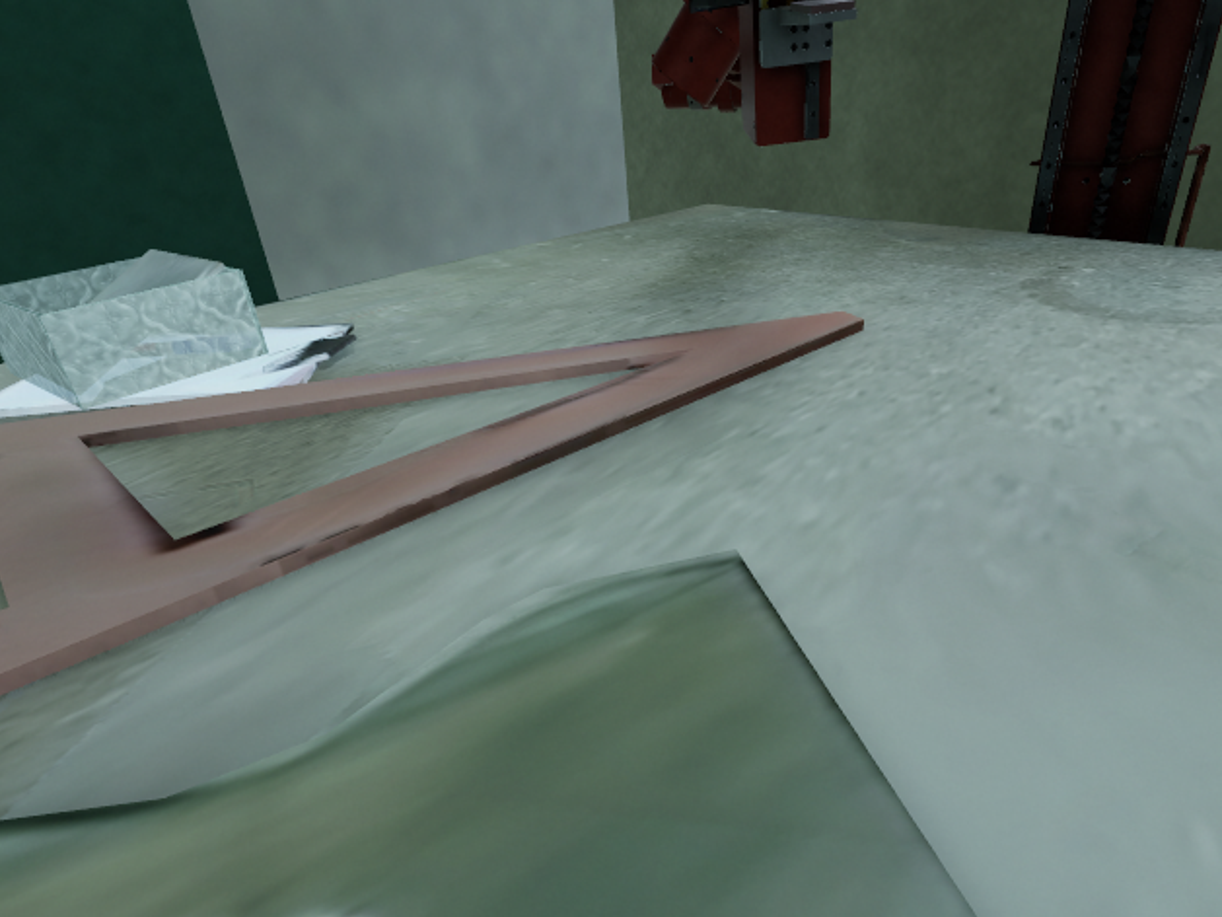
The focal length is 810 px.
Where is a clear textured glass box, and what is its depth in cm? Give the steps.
Pixel: (216, 331)
Edges: (2, 355), (252, 304)
Size in the image = sqrt((252 - 2)**2 + (355 - 304)**2) = 255 px
True size ~ 18.5 cm
Distance from the camera = focal length * true size / size in the image = 810 * 18.5 / 255 = 58.8 cm
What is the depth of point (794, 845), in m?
0.207
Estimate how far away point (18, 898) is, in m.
0.209
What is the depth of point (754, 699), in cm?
25.4
